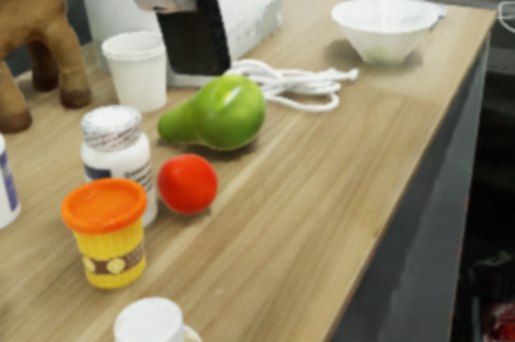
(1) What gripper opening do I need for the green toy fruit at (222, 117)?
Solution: roughly 5.7 cm
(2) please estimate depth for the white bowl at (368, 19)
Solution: roughly 76.5 cm
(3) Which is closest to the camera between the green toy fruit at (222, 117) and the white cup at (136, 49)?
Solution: the green toy fruit
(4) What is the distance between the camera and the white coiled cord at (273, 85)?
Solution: roughly 63.7 cm
